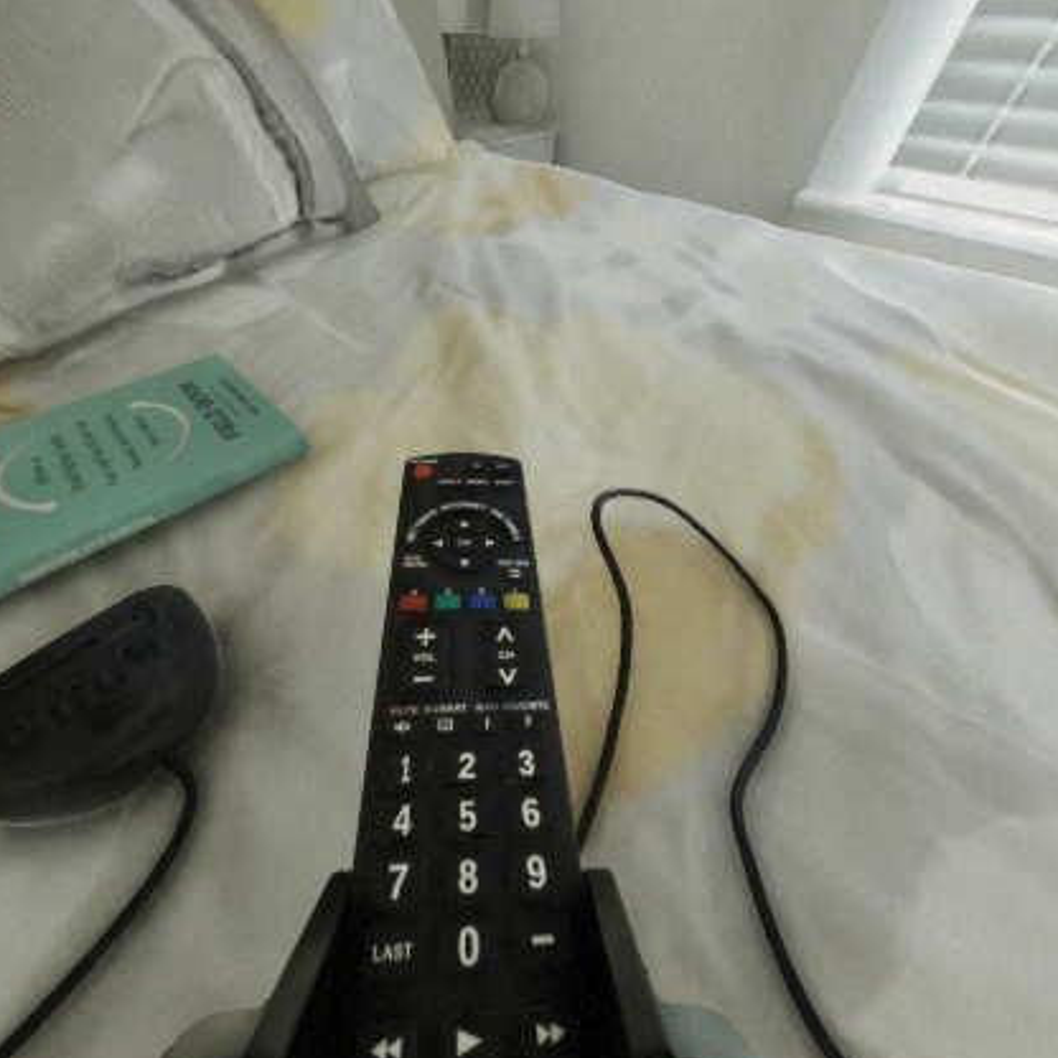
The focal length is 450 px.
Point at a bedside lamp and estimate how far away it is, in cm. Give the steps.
Location: (527, 16)
Edges: (488, 24), (559, 26)
Span in pixels = sqrt((559 - 488)**2 + (26 - 24)**2) = 71 px
True span ~ 16.7 cm
Distance from the camera = focal length * true span / span in pixels = 450 * 16.7 / 71 = 105.8 cm
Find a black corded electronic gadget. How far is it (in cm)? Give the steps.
Location: (31, 715)
Edges: (31, 653), (121, 798)
Span in pixels = sqrt((121 - 31)**2 + (798 - 653)**2) = 171 px
True span ~ 7.1 cm
Distance from the camera = focal length * true span / span in pixels = 450 * 7.1 / 171 = 18.7 cm
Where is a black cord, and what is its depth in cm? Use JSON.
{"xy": [588, 815], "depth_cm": 18.6}
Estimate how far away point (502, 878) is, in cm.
9.4
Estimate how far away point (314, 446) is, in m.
0.34
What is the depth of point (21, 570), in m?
0.24
